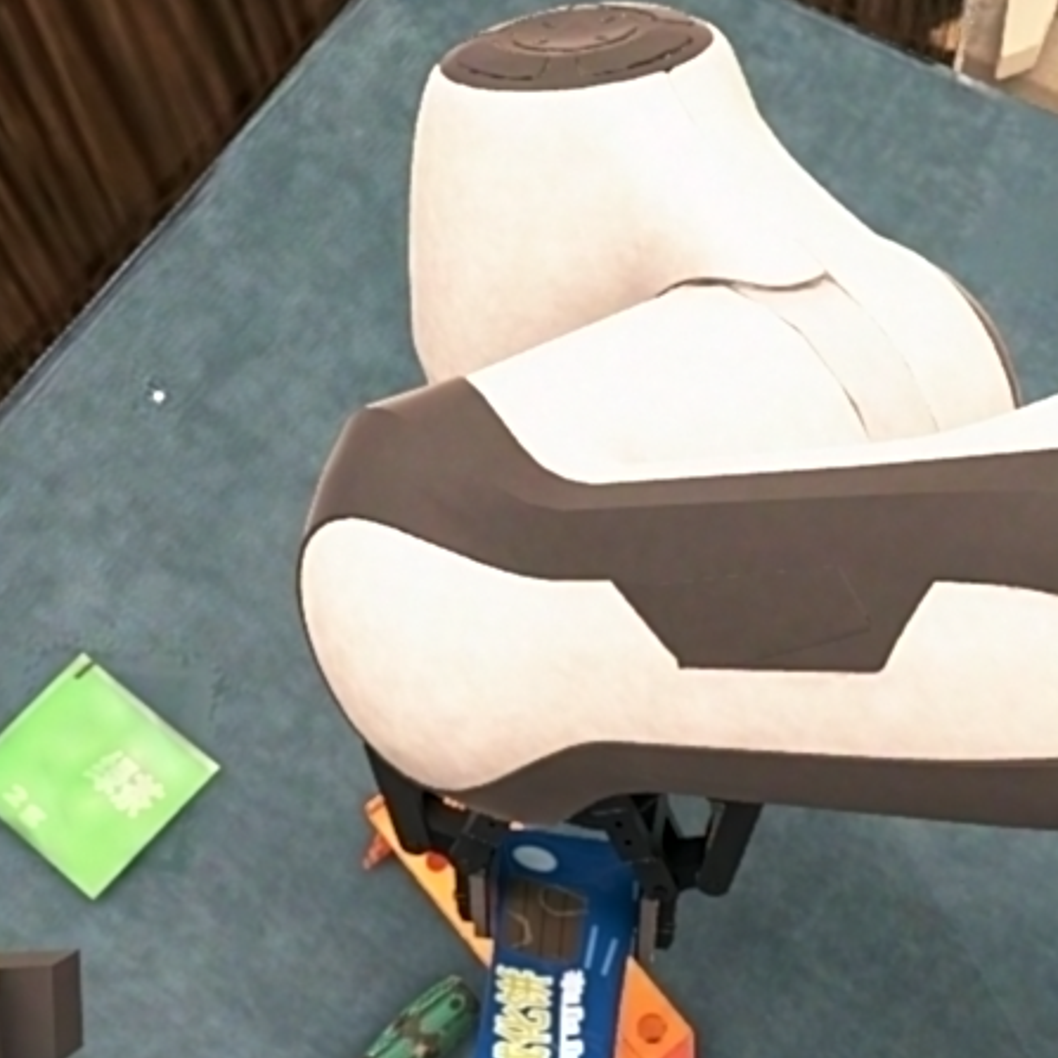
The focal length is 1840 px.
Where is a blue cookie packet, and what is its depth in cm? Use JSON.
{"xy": [566, 917], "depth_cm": 66.0}
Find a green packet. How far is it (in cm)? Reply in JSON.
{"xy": [100, 808], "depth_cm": 89.4}
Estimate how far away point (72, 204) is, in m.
1.515
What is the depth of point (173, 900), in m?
0.881
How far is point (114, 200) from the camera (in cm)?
154.3
